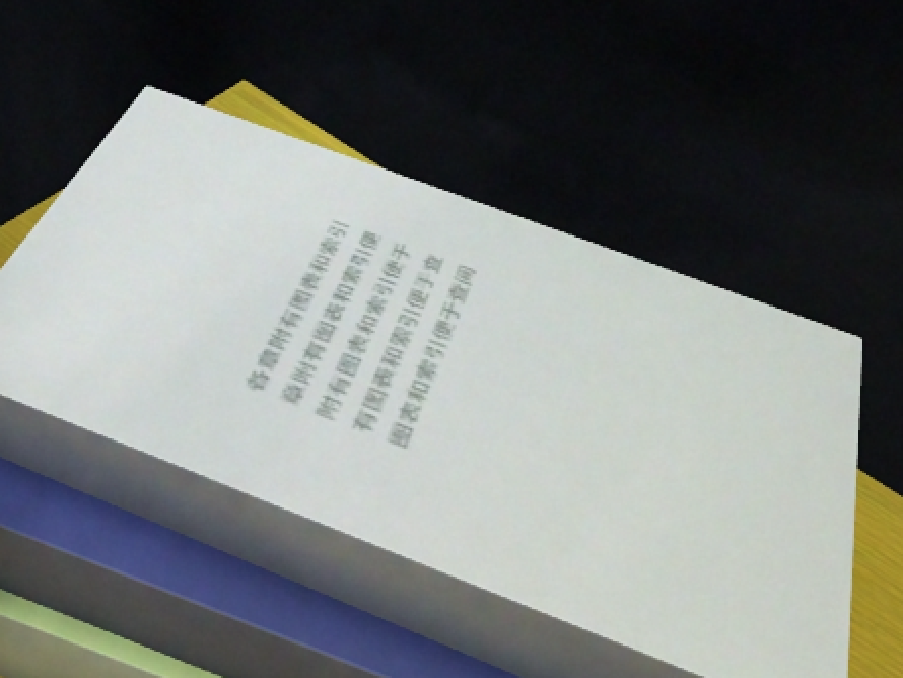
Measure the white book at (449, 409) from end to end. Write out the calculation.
Real span ≈ 25.8 cm
Edges: (28, 234), (852, 577)
Apparent span = √((852 - 28)² + (577 - 234)²) = 893 px
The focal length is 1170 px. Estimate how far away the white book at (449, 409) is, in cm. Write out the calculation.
Distance = focal length · real span / apparent span = 1170 · 25.8 / 893 = 33.8 cm
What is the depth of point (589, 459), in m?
0.336
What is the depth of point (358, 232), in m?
0.386
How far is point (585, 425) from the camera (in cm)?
34.4
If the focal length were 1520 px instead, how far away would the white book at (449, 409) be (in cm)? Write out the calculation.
Distance = focal length · real span / apparent span = 1520 · 25.8 / 893 = 43.9 cm
